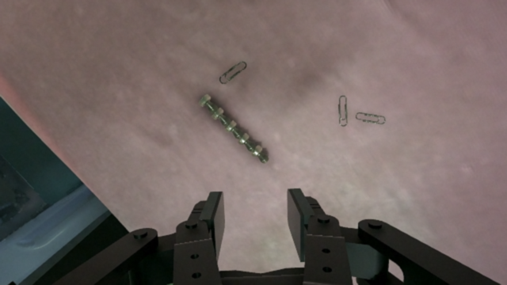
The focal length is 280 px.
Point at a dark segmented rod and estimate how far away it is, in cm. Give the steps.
Location: (249, 146)
Edges: (202, 97), (266, 162)
Size in pixels = sqrt((266 - 202)^2 + (162 - 97)^2) = 91 px
True size: about 8.0 cm
Depth = focal length * true size / size in pixels = 280 * 8.0 / 91 = 24.6 cm
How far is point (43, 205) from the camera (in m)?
0.438
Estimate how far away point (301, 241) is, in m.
0.124
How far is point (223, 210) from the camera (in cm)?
15.3
